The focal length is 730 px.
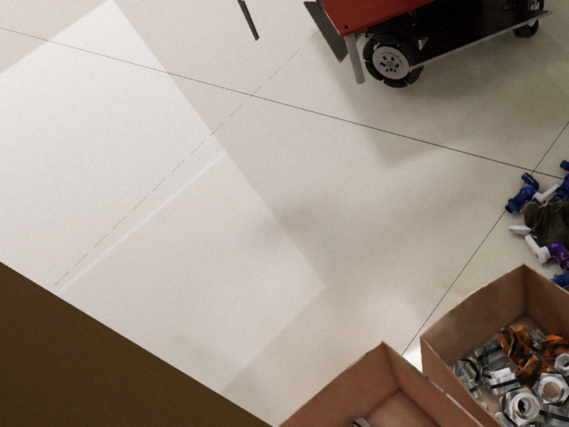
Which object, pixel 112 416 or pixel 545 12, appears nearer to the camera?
pixel 112 416

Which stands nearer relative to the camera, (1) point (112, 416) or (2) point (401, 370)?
(1) point (112, 416)

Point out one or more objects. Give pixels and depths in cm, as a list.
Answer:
- dark cloth rag [548,223]: 127.4 cm
- fitting [516,345]: 108.5 cm

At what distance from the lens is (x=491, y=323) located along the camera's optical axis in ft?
3.831

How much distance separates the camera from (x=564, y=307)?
1080 millimetres

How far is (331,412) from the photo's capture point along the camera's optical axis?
3.605 feet

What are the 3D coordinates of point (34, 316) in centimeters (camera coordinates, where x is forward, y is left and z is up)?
(46.0, 15.7, -6.4)

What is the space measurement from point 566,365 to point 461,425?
21.5 centimetres

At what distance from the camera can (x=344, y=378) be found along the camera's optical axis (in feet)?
3.545

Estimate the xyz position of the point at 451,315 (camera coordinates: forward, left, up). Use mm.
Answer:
(1098, -250, -153)

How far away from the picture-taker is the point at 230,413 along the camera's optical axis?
0.369 metres

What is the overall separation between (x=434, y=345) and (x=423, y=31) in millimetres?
790

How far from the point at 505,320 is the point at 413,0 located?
668mm

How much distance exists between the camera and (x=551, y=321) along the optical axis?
1.135m

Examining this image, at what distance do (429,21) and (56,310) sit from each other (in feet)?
4.471

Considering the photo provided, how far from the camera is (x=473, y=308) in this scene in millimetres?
1124

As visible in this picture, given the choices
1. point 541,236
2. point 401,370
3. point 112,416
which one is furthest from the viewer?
point 541,236

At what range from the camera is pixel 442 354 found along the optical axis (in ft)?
3.750
